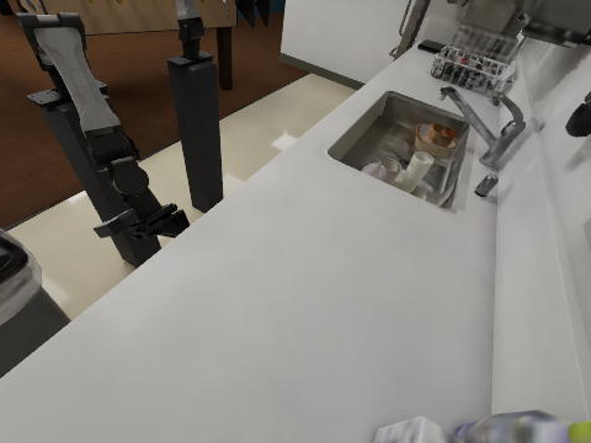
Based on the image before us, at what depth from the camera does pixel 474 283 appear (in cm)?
58.9

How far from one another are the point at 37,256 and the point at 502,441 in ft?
6.170

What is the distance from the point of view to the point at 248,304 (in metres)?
0.481

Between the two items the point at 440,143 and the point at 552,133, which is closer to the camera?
the point at 552,133

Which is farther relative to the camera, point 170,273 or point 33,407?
point 170,273

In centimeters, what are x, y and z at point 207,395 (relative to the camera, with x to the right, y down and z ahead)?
(-12.3, 24.4, 38.4)

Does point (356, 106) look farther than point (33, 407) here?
Yes

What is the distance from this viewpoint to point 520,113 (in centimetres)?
82.6

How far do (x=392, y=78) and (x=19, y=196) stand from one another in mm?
2226

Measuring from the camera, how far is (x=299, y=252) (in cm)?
57.4

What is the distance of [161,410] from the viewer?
0.365m

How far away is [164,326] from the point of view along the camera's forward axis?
0.436 m

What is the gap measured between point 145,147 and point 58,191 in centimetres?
64.6

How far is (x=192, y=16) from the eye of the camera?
3.386 feet

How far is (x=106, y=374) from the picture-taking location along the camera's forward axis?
0.383m

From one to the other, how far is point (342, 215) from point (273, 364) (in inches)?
14.68

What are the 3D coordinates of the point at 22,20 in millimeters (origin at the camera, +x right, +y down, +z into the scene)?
(-461, -341, 467)
